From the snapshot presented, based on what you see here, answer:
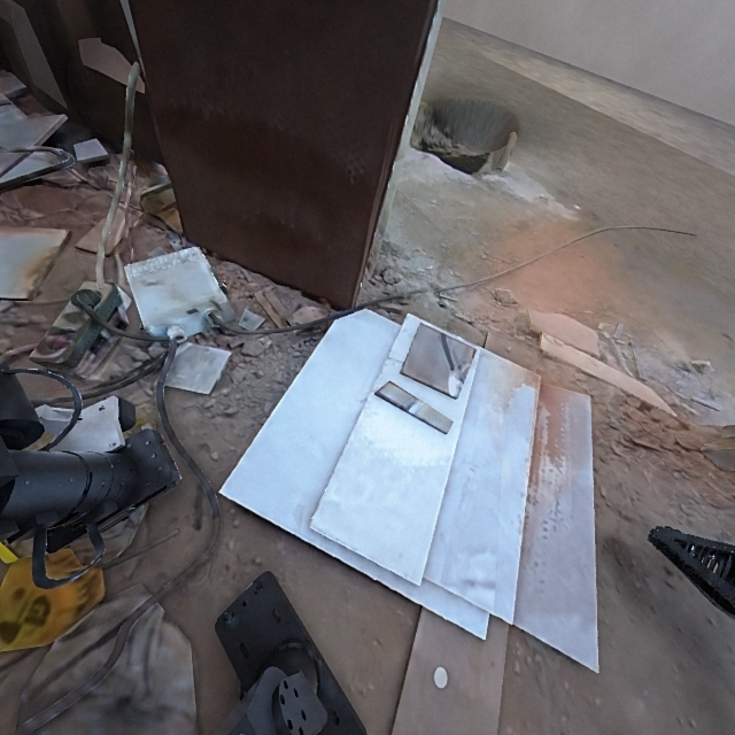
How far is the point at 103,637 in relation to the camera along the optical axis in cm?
25.2

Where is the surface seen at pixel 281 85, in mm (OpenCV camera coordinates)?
(-115, -380, 309)

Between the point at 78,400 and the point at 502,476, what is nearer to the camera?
the point at 78,400

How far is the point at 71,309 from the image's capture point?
1.237 feet

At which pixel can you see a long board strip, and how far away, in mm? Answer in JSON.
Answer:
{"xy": [436, 698], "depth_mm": 269}

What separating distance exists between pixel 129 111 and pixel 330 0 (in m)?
0.364

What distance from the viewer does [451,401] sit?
0.405 m

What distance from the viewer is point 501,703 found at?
0.920ft

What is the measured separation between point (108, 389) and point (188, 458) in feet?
0.563

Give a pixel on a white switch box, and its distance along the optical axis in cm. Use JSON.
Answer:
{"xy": [180, 314], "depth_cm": 38.8}

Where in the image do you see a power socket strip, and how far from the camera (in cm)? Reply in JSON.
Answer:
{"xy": [87, 347], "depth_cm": 37.1}

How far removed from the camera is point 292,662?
0.236 meters

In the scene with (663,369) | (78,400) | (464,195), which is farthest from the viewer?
(464,195)

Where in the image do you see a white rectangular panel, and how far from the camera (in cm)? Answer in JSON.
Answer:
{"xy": [411, 473], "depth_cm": 34.6}

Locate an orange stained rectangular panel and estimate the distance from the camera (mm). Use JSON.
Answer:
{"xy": [563, 422], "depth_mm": 435}

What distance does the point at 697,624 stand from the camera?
0.339 metres

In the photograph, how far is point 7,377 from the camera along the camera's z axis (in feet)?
0.583

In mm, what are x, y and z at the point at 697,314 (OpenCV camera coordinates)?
(1265, -205, 878)

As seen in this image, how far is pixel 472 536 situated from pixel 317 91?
645 mm

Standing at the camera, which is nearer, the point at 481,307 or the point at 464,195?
the point at 481,307

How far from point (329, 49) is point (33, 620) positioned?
27.95 inches

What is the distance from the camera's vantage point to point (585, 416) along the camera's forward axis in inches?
17.31
